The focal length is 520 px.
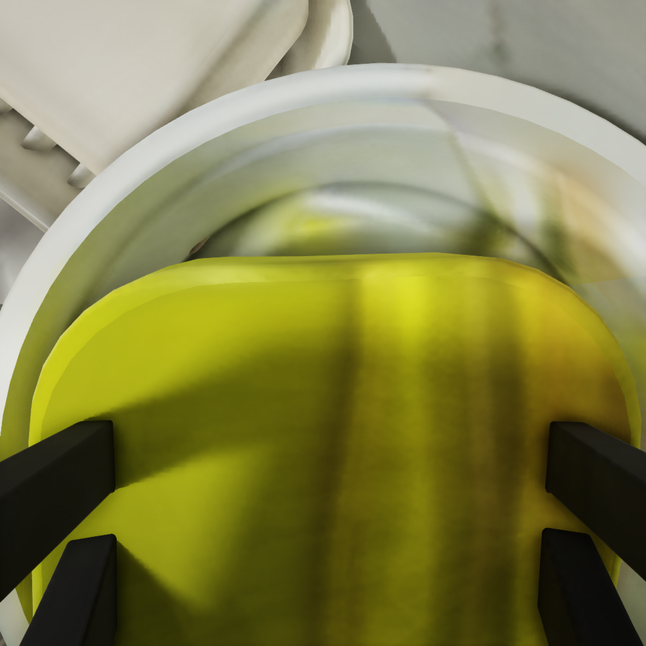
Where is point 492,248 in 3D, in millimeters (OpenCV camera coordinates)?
(36, -16, 110)

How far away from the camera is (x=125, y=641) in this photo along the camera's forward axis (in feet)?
0.240

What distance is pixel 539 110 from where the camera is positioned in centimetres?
7.4

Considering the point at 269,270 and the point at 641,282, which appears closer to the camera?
the point at 269,270

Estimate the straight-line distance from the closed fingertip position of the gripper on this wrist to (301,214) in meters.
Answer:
0.046

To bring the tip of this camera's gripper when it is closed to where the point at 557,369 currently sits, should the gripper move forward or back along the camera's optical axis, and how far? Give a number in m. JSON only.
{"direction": "back", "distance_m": 0.018}

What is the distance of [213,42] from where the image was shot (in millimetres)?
87

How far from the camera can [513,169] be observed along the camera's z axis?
88 mm

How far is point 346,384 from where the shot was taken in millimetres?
72

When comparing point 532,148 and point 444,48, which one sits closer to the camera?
point 532,148

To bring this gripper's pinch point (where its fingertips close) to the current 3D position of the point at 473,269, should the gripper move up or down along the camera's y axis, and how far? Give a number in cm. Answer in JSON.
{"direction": "up", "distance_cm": 2.5}

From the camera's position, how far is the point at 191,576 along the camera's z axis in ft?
0.242

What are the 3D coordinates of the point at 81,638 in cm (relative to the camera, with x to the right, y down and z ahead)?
(-3.0, 3.9, 6.4)

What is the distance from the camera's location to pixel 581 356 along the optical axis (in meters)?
0.068

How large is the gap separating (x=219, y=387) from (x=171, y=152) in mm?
34

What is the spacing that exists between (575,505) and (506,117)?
53 mm

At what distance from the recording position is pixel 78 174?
0.392ft

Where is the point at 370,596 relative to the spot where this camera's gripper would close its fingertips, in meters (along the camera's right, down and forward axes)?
(0.006, 0.023, -0.009)

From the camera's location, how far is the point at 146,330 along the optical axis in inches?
2.72

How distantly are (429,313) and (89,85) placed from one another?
6.8cm

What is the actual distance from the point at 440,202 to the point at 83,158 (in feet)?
0.226

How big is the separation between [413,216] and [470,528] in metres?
0.063

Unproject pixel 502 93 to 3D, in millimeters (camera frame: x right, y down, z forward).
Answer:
(26, -33, 74)

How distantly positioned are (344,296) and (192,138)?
31 millimetres

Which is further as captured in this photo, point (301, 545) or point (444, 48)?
point (444, 48)
